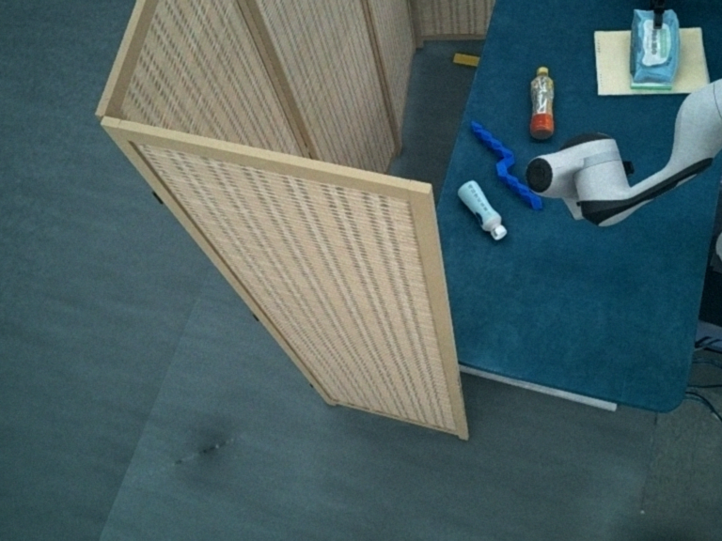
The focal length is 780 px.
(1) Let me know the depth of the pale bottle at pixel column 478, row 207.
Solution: 6.7 ft
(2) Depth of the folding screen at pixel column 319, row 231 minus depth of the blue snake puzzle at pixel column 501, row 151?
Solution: -2.7 ft
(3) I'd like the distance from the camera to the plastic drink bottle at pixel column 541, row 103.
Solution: 7.0 ft
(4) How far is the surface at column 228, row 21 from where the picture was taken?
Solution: 5.1 ft
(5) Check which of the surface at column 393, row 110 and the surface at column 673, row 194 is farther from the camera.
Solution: The surface at column 393, row 110
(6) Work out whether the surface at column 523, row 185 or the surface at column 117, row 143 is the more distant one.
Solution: The surface at column 523, row 185
